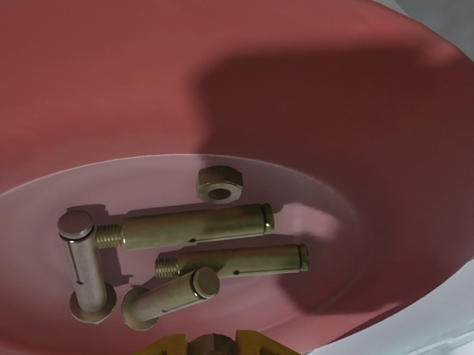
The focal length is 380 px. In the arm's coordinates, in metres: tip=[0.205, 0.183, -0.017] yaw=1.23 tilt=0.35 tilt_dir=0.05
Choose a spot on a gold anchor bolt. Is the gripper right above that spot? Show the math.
Gold anchor bolt: pixel (133, 229)
Where the gripper would land: (191, 202)
Error right in the image ≈ -0.020 m
Error up in the image ≈ -0.002 m
Image right, in the arm's axes = (cos(yaw), sin(yaw)) = (cos(1.23), sin(1.23)) = (0.334, 0.942)
Image up, in the arm's axes = (-sin(yaw), cos(yaw)) = (-0.942, 0.334)
Move = error right × image right + error up × image up = -0.020 × (0.334, 0.942) + (-0.002) × (-0.942, 0.334) = (-0.005, -0.020) m
New position = tip + move = (0.205, 0.183) + (-0.005, -0.020) = (0.200, 0.163) m
Distance to move = √((-0.005)² + (-0.020)²) = 0.021 m
Lined up (within 0.02 m)? 0.021 ≥ 0.02, so no
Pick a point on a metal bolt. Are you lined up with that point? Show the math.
Metal bolt: pixel (81, 262)
Where the gripper would land: (191, 202)
Error right in the image ≈ -0.038 m
Error up in the image ≈ -0.011 m
Image right, in the arm's axes = (cos(yaw), sin(yaw)) = (cos(1.23), sin(1.23)) = (0.334, 0.942)
Image up, in the arm's axes = (-sin(yaw), cos(yaw)) = (-0.942, 0.334)
Move = error right × image right + error up × image up = -0.038 × (0.334, 0.942) + (-0.011) × (-0.942, 0.334) = (-0.002, -0.039) m
New position = tip + move = (0.205, 0.183) + (-0.002, -0.039) = (0.203, 0.144) m
Distance to move = √((-0.002)² + (-0.039)²) = 0.039 m
Lined up (within 0.02 m)? 0.039 ≥ 0.02, so no
